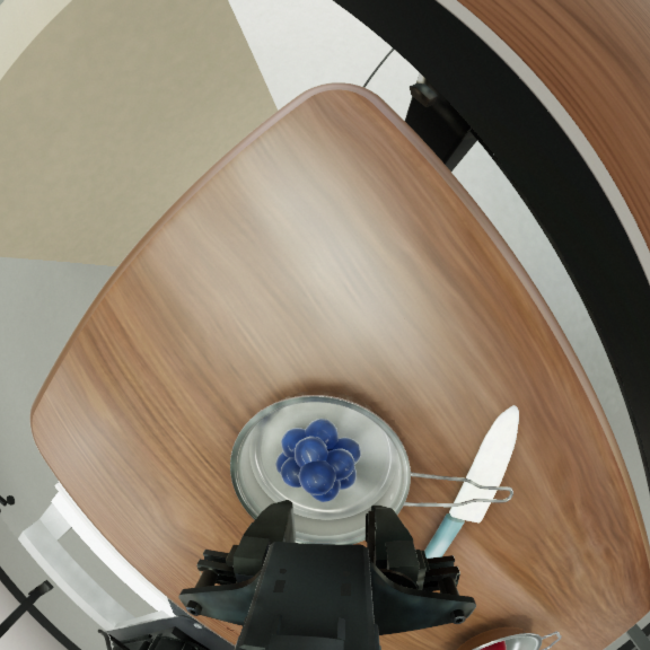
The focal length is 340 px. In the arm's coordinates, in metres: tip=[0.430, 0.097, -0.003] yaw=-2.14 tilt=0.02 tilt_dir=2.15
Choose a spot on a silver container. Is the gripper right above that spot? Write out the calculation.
Silver container: pixel (514, 634)
Where the gripper would land: (332, 497)
Offset right in the image ~ 0.155 m
Offset up in the image ~ -0.182 m
Image right, in the arm's axes = (cos(yaw), sin(yaw)) = (cos(-2.14), sin(-2.14)) = (-0.539, -0.842)
Image up, in the arm's axes = (-sin(yaw), cos(yaw)) = (0.842, -0.539)
Move = offset right * image right + offset up * image up = 0.155 * (-0.539, -0.842) + (-0.182) * (0.842, -0.539) = (-0.237, -0.032) m
Goal = tip + move = (0.430, 0.097) + (-0.237, -0.032) = (0.193, 0.065) m
Distance to move = sqrt((-0.237)**2 + (-0.032)**2) = 0.239 m
Lined up (within 0.02 m)? 0.239 >= 0.02, so no
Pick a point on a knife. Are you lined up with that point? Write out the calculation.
Knife: pixel (494, 450)
Where the gripper would land: (332, 497)
Offset right in the image ~ 0.100 m
Offset up in the image ~ 0.011 m
Image right, in the arm's axes = (cos(yaw), sin(yaw)) = (cos(-2.14), sin(-2.14)) = (-0.539, -0.842)
Image up, in the arm's axes = (-sin(yaw), cos(yaw)) = (0.842, -0.539)
Move = offset right * image right + offset up * image up = 0.100 * (-0.539, -0.842) + 0.011 * (0.842, -0.539) = (-0.045, -0.090) m
Goal = tip + move = (0.430, 0.097) + (-0.045, -0.090) = (0.385, 0.007) m
Distance to move = sqrt((-0.045)**2 + (-0.090)**2) = 0.101 m
Lined up (within 0.02 m)? 0.101 >= 0.02, so no
